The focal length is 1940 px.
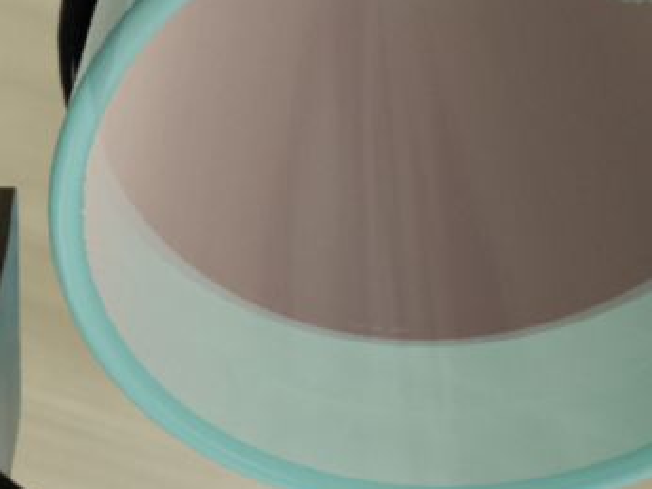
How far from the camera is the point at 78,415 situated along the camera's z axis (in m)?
0.409

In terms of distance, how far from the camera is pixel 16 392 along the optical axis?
156mm

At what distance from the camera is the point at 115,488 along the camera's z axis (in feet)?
1.392

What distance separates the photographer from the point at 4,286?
0.139m
